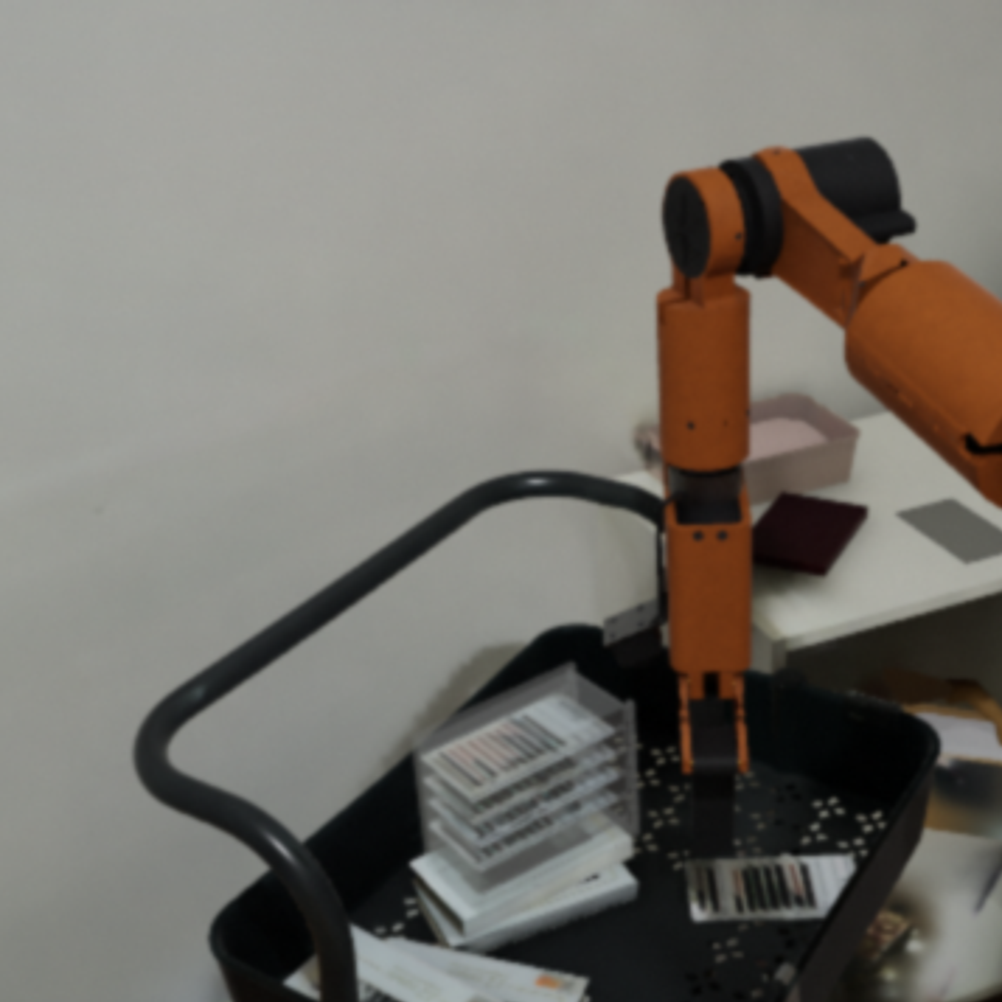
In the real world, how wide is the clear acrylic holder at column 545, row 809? Edge to edge, the clear acrylic holder at column 545, row 809 spans 0.13 m.
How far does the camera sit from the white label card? The distance from the camera to the white label card comes out to 0.89 m.
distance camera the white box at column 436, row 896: In this image, the depth of the white box at column 436, row 896 is roughly 0.87 m.
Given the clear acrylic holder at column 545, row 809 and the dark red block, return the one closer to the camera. Comparing how far the clear acrylic holder at column 545, row 809 and the dark red block are from the camera, the nearer is the clear acrylic holder.
